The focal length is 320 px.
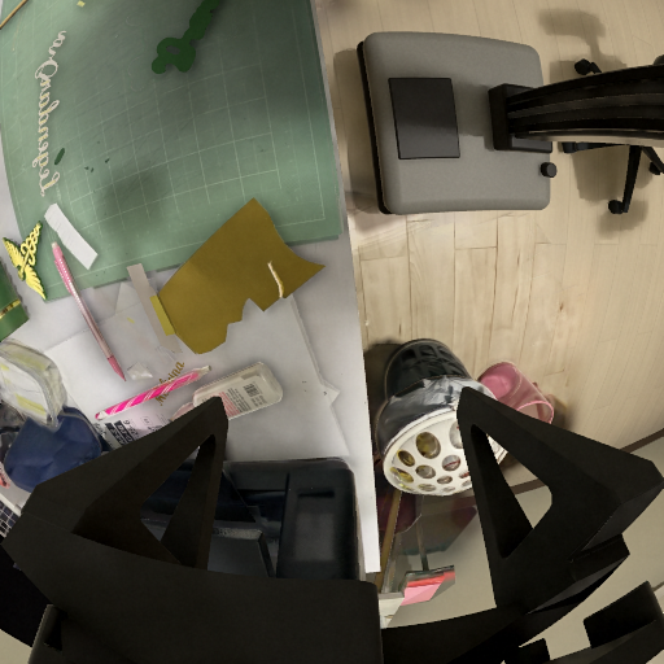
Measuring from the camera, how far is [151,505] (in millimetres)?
324

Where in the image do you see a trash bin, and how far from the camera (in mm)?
(411,394), 800 mm

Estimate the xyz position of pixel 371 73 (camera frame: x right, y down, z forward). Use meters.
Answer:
(0.089, -0.584, 0.566)

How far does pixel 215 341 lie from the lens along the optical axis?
0.830 feet

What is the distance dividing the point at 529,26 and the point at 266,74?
3.694 feet

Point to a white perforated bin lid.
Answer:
(440, 423)

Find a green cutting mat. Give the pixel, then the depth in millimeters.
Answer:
(232, 116), 172 millimeters

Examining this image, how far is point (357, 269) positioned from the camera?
38.93 inches

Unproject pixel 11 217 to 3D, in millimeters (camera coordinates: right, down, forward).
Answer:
(-314, -112, 191)

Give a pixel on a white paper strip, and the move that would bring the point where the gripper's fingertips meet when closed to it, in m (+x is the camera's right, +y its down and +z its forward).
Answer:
(71, 237), offset (-0.222, -0.107, 0.087)

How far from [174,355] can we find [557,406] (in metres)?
1.653

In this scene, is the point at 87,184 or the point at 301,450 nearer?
the point at 87,184

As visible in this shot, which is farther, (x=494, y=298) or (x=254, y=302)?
(x=494, y=298)

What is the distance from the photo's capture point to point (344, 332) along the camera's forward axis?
25.2 cm

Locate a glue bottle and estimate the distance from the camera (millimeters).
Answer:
(243, 393), 258 millimeters

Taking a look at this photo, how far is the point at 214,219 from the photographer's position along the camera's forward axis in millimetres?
207

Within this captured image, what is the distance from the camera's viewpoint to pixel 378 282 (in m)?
1.009

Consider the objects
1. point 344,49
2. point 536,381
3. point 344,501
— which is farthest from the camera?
point 536,381

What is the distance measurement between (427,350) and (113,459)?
1.039 m

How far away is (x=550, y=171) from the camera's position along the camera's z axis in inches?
24.04

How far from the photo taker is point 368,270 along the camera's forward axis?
39.00 inches

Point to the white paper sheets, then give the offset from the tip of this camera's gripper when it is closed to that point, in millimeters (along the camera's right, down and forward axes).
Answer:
[295, 363], offset (-34, -2, 148)

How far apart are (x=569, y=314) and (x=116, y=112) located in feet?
4.692
